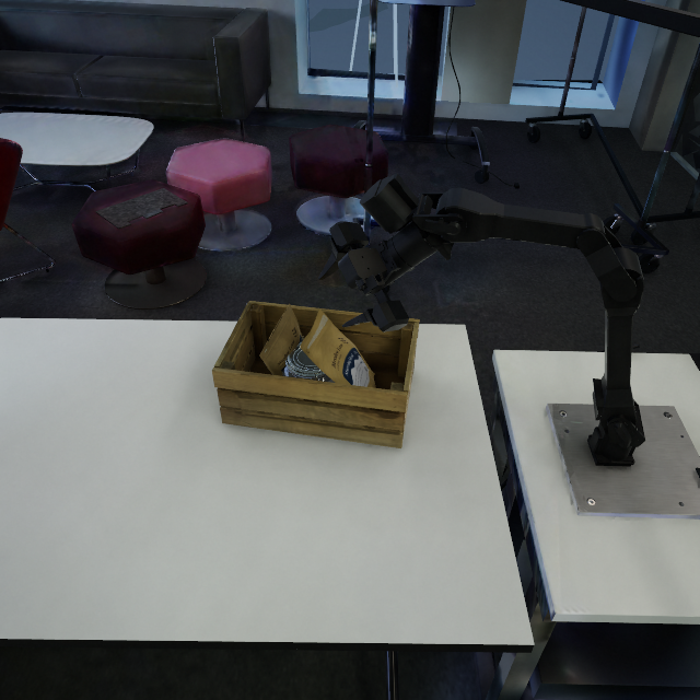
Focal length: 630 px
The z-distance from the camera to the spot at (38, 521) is 104.3 centimeters.
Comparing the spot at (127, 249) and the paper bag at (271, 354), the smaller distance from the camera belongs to the paper bag at (271, 354).
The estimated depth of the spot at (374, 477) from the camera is 112.1 centimeters.
